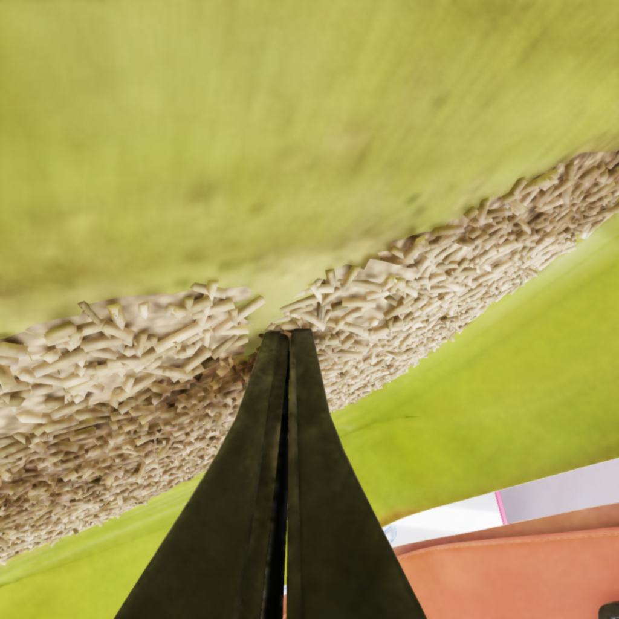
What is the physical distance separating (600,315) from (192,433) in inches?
6.24

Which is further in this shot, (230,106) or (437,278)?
(437,278)

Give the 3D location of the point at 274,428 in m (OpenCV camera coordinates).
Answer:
(-0.007, 0.022, 0.076)

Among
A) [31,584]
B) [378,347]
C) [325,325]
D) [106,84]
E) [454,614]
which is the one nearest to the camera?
[106,84]

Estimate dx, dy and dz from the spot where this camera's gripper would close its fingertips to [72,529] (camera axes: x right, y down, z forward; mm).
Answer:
(-106, 87, 82)

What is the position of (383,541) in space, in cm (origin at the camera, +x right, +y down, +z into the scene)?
(1.1, 3.5, 6.1)

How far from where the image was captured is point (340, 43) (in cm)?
4.1

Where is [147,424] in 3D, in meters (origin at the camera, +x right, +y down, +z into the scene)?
(-0.042, 0.029, 0.104)

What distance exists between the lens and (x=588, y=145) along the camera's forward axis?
0.09m

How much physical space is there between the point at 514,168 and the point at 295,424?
0.07 m

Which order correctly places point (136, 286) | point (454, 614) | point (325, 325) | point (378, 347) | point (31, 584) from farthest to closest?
point (454, 614)
point (31, 584)
point (378, 347)
point (325, 325)
point (136, 286)

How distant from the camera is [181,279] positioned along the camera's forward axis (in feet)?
0.21

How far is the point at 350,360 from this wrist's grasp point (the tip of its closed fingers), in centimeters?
3.7

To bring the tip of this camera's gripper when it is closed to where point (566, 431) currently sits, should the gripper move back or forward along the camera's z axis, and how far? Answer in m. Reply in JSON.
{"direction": "forward", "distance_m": 0.076}

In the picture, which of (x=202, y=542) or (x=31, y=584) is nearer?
(x=202, y=542)

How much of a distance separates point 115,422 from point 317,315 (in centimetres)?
5.4

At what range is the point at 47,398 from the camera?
7.3 centimetres

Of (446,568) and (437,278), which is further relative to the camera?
(446,568)

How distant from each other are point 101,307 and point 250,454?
0.115 feet

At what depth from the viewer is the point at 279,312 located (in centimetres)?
9.1

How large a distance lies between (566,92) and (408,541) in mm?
428

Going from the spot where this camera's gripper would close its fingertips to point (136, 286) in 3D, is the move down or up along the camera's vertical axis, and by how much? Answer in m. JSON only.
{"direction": "up", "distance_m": 0.019}

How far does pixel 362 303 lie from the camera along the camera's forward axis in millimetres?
91

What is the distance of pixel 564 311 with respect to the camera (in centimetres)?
16.8

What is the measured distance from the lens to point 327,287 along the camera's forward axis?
0.09 metres

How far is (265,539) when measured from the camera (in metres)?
0.06

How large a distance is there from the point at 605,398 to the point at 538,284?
0.05m
